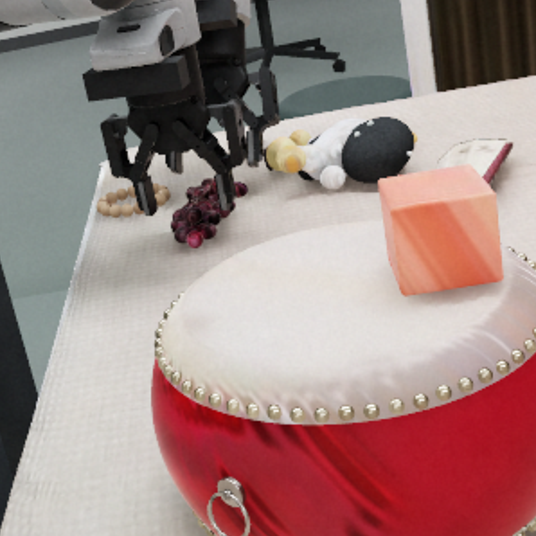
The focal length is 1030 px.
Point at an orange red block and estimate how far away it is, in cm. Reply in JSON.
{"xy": [434, 225], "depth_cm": 52.1}
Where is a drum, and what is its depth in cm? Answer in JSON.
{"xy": [466, 428], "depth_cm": 47.6}
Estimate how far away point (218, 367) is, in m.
0.52
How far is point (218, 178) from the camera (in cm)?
99.5
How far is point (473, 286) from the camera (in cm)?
53.3
